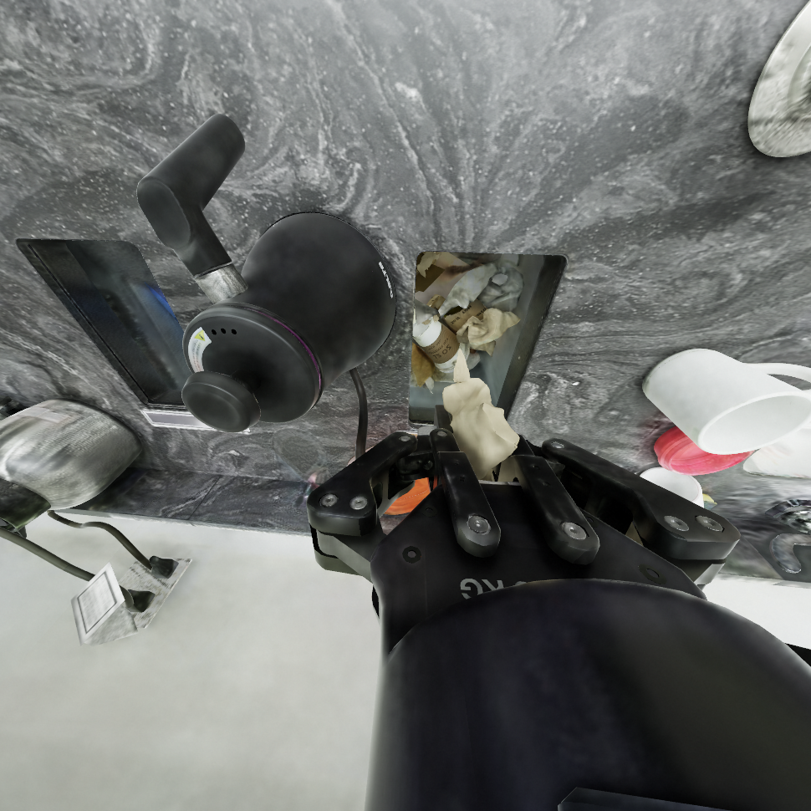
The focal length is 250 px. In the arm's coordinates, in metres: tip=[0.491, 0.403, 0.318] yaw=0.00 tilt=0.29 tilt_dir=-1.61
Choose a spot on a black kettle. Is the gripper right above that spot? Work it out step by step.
Black kettle: at (340, 294)
Going straight down, the gripper lands at: (437, 274)
Error right in the picture ≈ -0.088 m
Error up in the picture ≈ 0.063 m (measured in the arm's xy plane; from this camera angle, the point appears below the landing spot)
Picture right, in the arm's axes = (cos(yaw), sin(yaw)) = (cos(0.00), sin(0.00)) = (1.000, 0.000)
Picture up, in the arm's axes = (-sin(yaw), cos(yaw)) = (0.000, 1.000)
Move = error right × picture right + error up × picture up = -0.088 × (1.000, 0.000) + 0.063 × (0.000, 1.000) = (-0.088, 0.063) m
Target = tip + move = (0.491, 0.403) + (-0.088, 0.063) = (0.403, 0.466) m
Length of the move = √((-0.088)² + 0.063²) = 0.108 m
Lined up (within 0.02 m)? 0.108 ≥ 0.02, so no
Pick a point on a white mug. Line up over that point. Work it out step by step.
White mug: at (705, 385)
Going straight down, the gripper lands at: (437, 274)
Error right in the picture ≈ 0.253 m
Error up in the picture ≈ -0.031 m
Picture right, in the arm's axes = (cos(yaw), sin(yaw)) = (cos(0.00), sin(0.00)) = (1.000, 0.000)
Picture up, in the arm's axes = (-sin(yaw), cos(yaw)) = (0.000, 1.000)
Move = error right × picture right + error up × picture up = 0.253 × (1.000, 0.000) + (-0.031) × (0.000, 1.000) = (0.253, -0.031) m
Target = tip + move = (0.491, 0.403) + (0.253, -0.031) = (0.744, 0.372) m
Length of the move = √(0.253² + (-0.031)²) = 0.255 m
Lined up before the move (within 0.02 m)? 0.255 ≥ 0.02, so no
